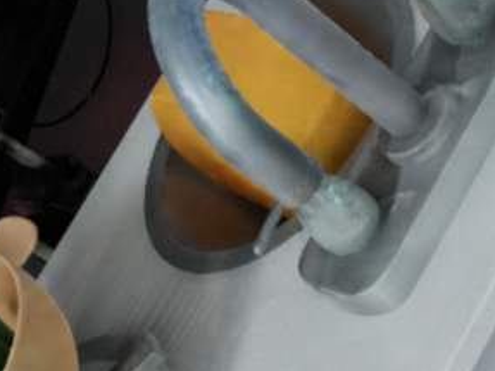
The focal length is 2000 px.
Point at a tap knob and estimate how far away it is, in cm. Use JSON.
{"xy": [344, 211], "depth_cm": 77.3}
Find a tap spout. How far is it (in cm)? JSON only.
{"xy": [373, 88], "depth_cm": 77.7}
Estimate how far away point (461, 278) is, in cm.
76.3
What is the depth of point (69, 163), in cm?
137.2
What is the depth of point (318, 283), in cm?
79.5
